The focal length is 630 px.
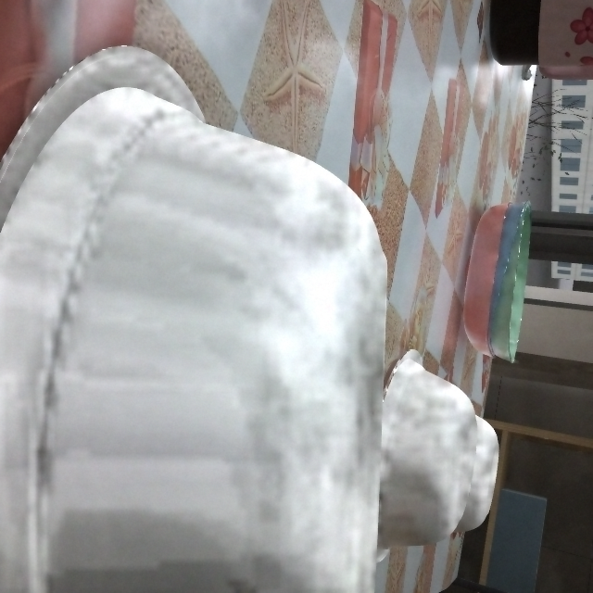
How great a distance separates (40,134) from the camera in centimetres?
8.4

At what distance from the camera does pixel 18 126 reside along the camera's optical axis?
11.2 cm

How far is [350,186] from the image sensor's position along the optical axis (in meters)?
0.28

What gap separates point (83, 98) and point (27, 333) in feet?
0.14

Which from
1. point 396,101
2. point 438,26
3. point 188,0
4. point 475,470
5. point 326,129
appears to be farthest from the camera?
point 475,470

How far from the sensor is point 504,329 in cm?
55.2

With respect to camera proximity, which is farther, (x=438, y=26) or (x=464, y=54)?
(x=464, y=54)

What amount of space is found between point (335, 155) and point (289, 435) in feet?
0.65

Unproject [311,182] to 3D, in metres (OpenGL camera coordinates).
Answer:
(0.002, 0.018, -0.102)

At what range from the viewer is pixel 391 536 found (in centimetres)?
37.3

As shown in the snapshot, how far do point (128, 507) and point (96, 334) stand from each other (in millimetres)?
21

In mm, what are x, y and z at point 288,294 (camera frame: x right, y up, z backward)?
(-1, 0, -84)

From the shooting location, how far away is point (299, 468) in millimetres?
79

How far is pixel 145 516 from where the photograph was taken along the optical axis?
7.4 cm

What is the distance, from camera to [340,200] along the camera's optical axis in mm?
103

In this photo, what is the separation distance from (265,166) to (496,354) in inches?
21.96

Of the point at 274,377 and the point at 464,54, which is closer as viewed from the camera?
the point at 274,377

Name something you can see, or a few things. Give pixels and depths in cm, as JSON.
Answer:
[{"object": "green dish", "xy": [509, 300], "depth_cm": 54.4}, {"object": "pink dish", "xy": [493, 228], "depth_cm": 56.7}]
